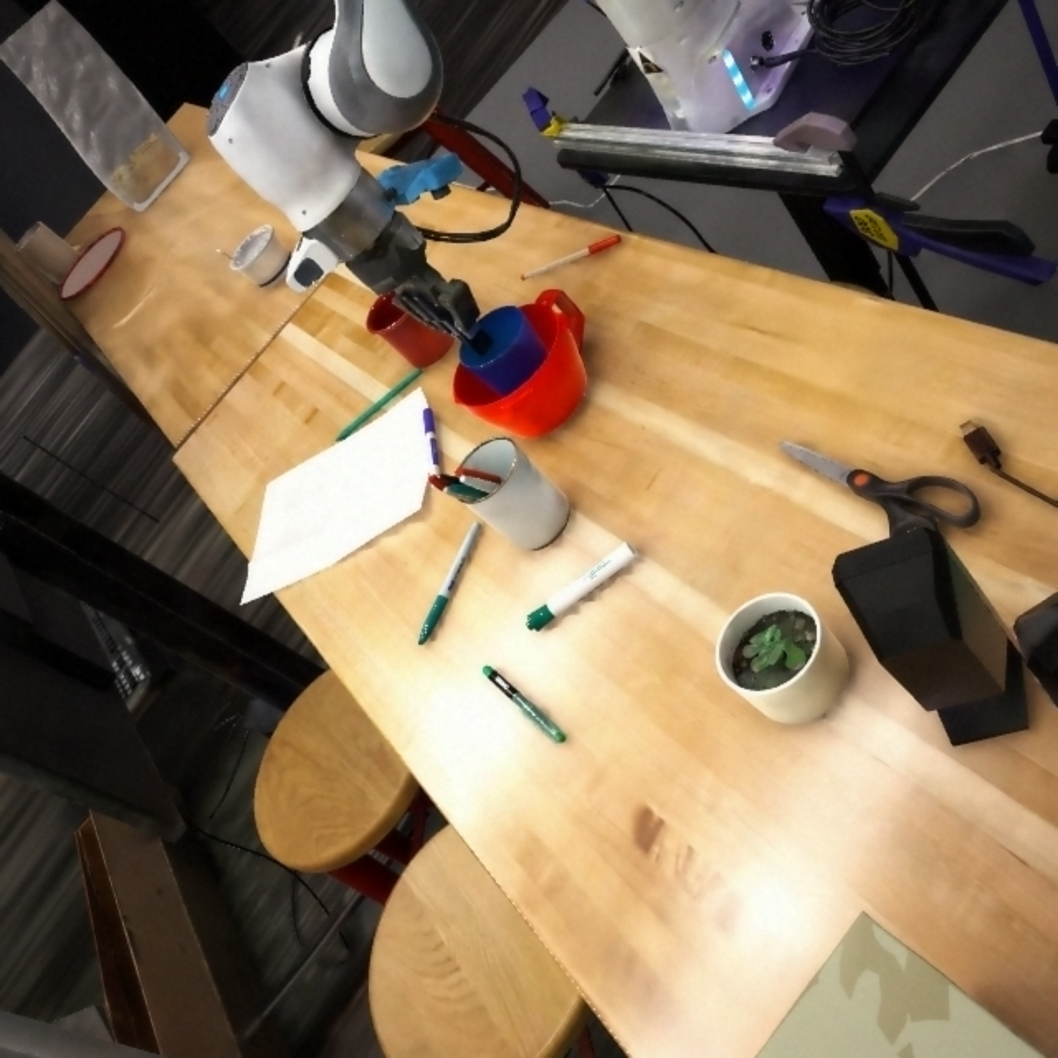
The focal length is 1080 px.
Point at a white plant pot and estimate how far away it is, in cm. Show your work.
Location: (777, 652)
Opposite edges: (735, 610), (831, 706)
Size in pixels = √((831 - 735)² + (706 - 610)²) = 136 px
Real size ≈ 9.4 cm
Depth = focal length · real size / size in pixels = 1080 · 9.4 / 136 = 74.6 cm
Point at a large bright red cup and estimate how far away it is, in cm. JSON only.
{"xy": [551, 395], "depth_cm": 108.9}
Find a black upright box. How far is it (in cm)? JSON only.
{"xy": [941, 652], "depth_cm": 60.0}
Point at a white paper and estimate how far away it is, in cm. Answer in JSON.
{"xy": [397, 467], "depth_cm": 128.1}
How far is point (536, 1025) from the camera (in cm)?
113.3
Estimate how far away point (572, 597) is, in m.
0.96
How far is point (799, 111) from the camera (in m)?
1.26
